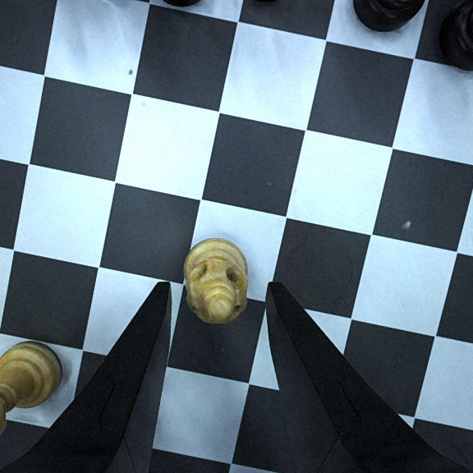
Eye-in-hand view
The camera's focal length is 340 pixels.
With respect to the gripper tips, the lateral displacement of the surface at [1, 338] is 99 millimeters to the left.
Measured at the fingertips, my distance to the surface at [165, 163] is 69 millimeters.
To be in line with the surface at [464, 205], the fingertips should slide 113 millimeters to the right.
